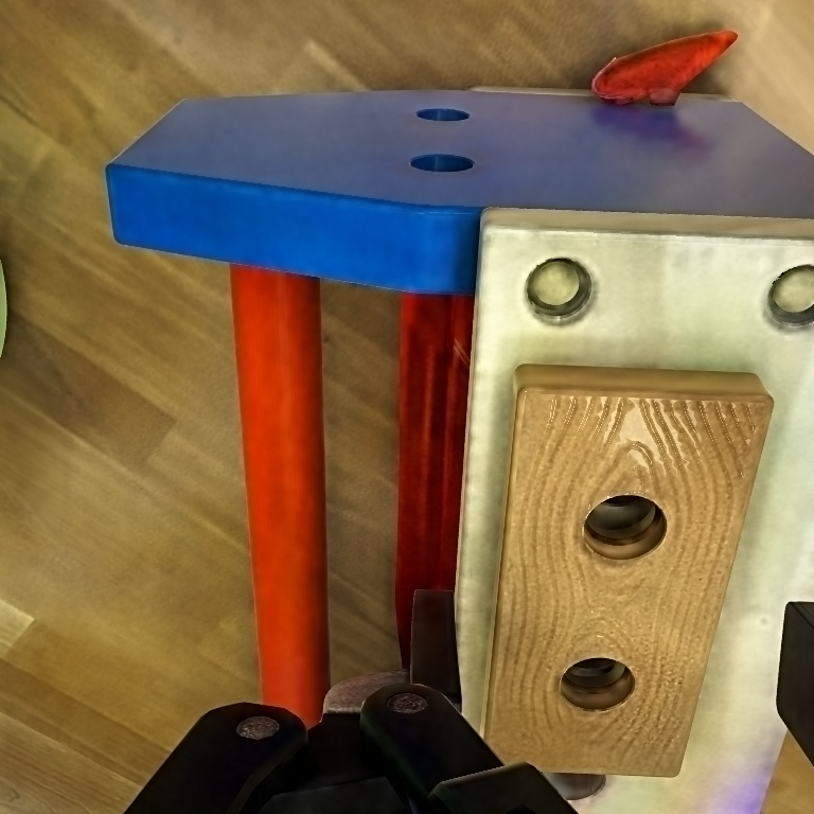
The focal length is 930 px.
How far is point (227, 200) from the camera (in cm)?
16.4
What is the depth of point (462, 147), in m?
0.185
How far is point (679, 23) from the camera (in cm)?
23.7
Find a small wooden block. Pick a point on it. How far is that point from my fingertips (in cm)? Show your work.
Where the fingertips would meet: at (611, 637), depth ~ 16.8 cm
Small wooden block: at (611, 418), depth ~ 14.5 cm
Ahead = object depth - fingertip depth = 14.5 - 16.8 = -2.3 cm
Right of the fingertips ~ -0.5 cm
Down from the fingertips ~ -4.0 cm
Straight-line distance = sqrt(ahead**2 + right**2 + down**2) = sqrt((-2.3)**2 + (-0.5)**2 + (-4.0)**2) = 4.6 cm
